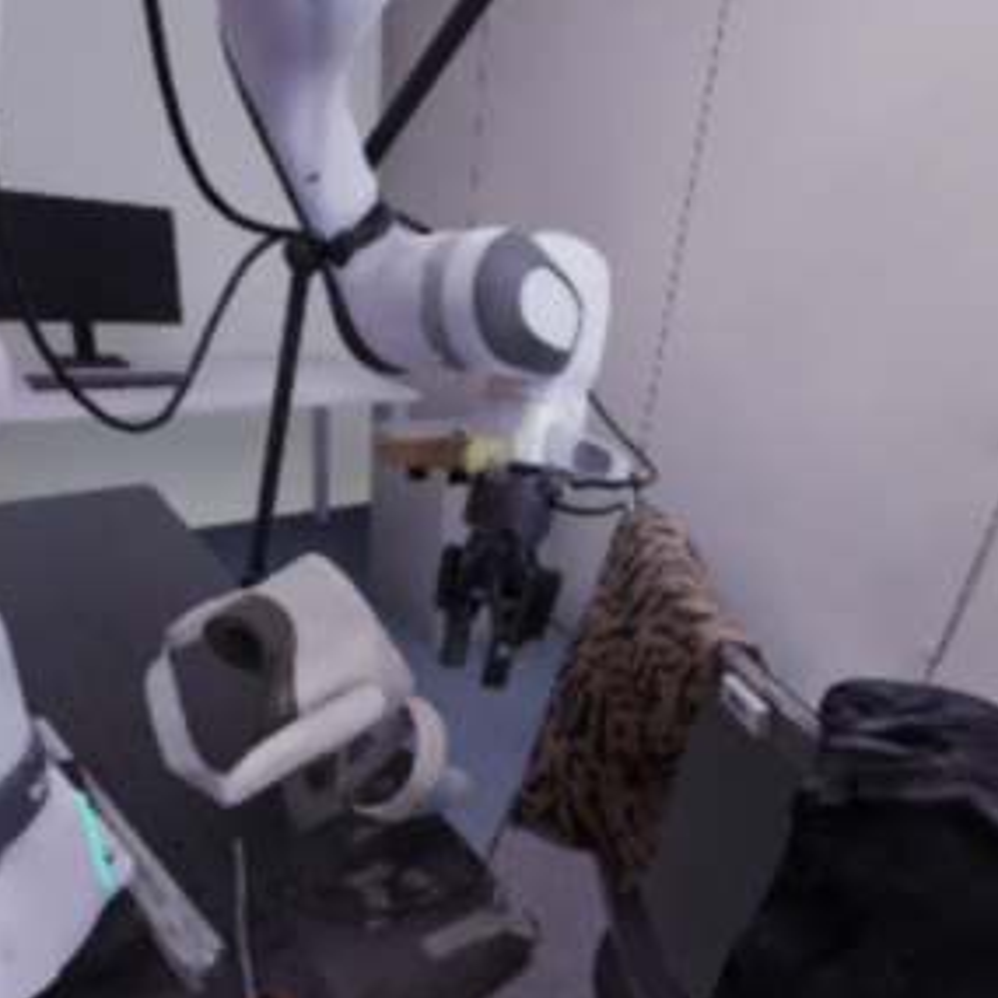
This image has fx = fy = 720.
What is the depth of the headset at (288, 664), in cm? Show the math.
True span ~ 17.5 cm
Edge pixels: (161, 749), (370, 610)
Span in the image = sqrt((370 - 161)**2 + (749 - 610)**2) = 251 px
Depth = focal length * true span / span in the image = 720 * 17.5 / 251 = 50.2 cm
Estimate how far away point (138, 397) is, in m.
2.117
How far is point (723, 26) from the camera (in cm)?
174.8
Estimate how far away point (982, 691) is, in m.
1.604
